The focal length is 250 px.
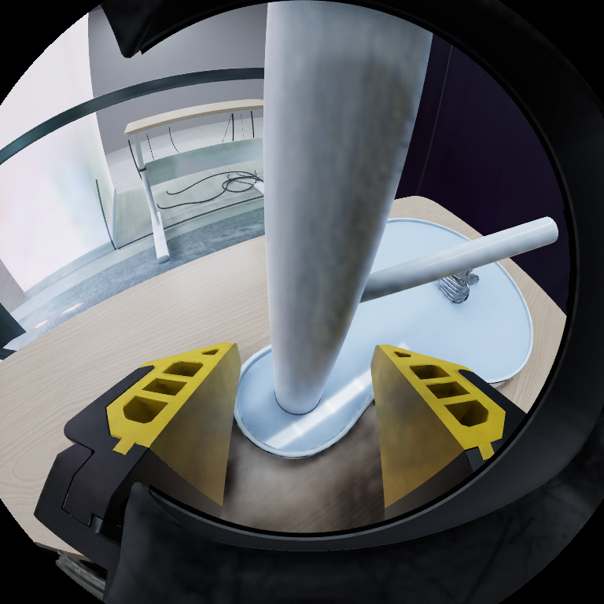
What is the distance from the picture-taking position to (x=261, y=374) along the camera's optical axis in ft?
0.374

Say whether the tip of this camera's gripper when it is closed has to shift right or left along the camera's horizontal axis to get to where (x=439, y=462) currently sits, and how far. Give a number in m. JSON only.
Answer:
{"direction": "right", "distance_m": 0.030}

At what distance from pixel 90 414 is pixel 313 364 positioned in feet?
0.192

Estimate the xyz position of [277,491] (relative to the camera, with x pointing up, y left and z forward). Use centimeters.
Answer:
(-8.4, 1.1, 8.8)

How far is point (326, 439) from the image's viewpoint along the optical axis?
0.096m

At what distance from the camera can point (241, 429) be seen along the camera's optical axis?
0.094 m

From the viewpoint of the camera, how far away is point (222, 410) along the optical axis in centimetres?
7.7

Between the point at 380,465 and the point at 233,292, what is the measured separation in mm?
134

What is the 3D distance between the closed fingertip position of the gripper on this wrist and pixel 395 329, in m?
0.064

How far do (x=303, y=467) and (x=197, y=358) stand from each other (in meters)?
0.070

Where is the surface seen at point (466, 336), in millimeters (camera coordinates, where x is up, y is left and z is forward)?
(-23, -107, 135)

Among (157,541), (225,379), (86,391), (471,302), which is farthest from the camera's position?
(471,302)

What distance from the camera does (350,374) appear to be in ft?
0.384

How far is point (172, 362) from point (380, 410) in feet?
0.251

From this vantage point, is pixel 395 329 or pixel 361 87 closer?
pixel 361 87

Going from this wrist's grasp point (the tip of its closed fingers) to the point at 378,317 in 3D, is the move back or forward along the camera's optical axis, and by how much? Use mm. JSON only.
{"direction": "forward", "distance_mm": 42}

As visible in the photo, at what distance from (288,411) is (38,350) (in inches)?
7.74

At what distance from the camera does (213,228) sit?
1240mm

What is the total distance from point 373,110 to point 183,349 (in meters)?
0.142

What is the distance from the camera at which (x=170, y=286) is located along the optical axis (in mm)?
160

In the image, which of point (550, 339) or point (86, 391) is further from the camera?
point (550, 339)

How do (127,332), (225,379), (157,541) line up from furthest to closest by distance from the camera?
1. (127,332)
2. (225,379)
3. (157,541)

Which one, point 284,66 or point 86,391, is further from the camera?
point 86,391

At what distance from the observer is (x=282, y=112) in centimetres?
2.2

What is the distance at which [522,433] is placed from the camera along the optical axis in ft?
0.031

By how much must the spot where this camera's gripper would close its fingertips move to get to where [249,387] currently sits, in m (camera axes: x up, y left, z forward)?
(-0.018, 0.026, 0.011)

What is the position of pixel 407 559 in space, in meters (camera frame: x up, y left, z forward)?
(-0.018, -0.007, 0.009)
